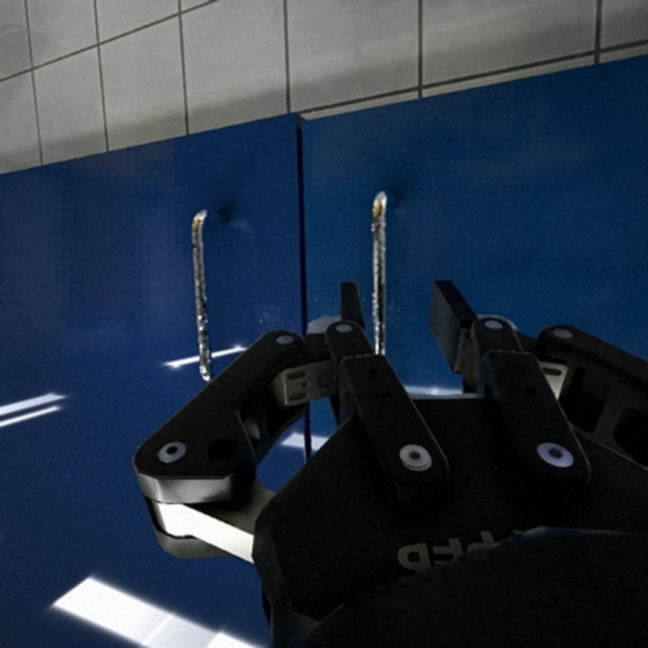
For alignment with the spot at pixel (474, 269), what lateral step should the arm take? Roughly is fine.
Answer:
right 2 in
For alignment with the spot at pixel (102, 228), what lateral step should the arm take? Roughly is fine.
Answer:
left 8 in
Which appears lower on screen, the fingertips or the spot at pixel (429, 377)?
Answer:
the spot at pixel (429, 377)
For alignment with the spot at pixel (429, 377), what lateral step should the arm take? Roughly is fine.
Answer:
right 1 in
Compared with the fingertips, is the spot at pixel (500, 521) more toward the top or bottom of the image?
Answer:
bottom
